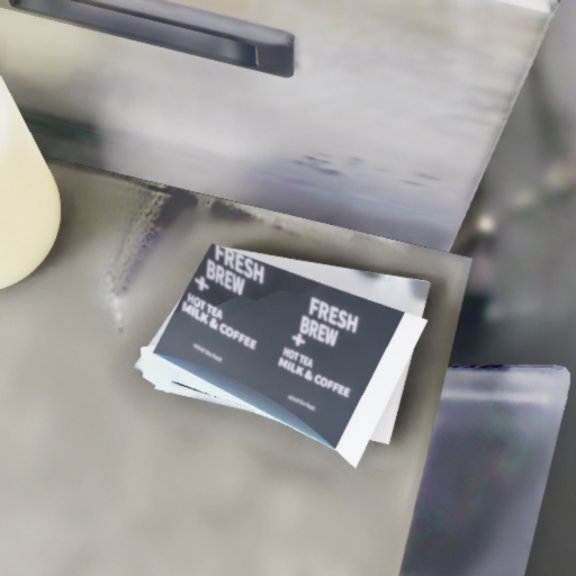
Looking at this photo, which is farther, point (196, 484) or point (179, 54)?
point (196, 484)

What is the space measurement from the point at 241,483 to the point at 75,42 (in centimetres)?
20.6

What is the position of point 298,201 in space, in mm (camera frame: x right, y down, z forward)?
(5, -41, 826)

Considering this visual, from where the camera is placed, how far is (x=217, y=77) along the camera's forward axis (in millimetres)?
661

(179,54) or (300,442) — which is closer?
(179,54)

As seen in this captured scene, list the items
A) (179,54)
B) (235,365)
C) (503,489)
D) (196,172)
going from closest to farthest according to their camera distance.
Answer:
(179,54) → (235,365) → (196,172) → (503,489)

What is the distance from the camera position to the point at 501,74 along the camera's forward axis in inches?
22.70

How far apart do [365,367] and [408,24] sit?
203 mm

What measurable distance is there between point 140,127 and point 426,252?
13.9 cm

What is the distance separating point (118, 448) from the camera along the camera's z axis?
2.450ft

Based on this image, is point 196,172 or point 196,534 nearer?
point 196,534

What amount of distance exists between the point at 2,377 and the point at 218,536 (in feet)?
0.386

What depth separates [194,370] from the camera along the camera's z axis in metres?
0.720

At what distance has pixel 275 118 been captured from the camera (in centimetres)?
69.7

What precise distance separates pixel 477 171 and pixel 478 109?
0.080 metres

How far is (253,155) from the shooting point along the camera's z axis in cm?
76.3

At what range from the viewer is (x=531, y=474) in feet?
3.339

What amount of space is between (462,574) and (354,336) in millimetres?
340

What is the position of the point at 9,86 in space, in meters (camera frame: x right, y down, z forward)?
(-0.122, -0.089, 0.753)

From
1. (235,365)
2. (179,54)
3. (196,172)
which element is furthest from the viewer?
(196,172)

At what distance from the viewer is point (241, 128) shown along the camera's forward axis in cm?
72.5

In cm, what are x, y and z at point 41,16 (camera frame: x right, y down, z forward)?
(-9.1, -10.0, 63.1)

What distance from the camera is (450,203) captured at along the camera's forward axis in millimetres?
756
